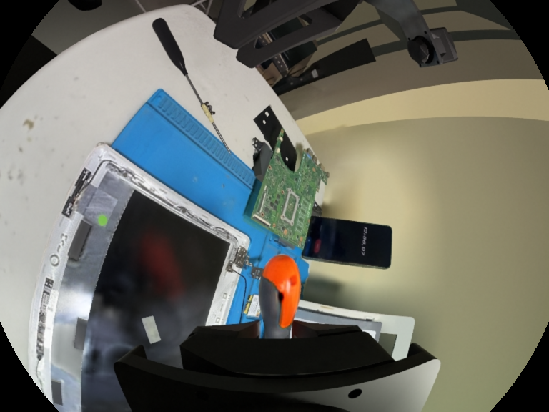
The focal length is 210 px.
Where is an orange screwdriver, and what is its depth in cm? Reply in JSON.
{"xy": [279, 318], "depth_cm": 11.3}
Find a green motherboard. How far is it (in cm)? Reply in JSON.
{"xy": [287, 219], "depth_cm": 27.6}
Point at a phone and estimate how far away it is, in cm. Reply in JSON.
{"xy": [349, 244], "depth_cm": 32.7}
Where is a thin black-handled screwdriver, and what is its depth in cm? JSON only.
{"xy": [169, 41], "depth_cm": 15.6}
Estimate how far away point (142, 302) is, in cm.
14.1
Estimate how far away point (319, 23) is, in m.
0.10
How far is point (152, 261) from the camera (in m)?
0.16
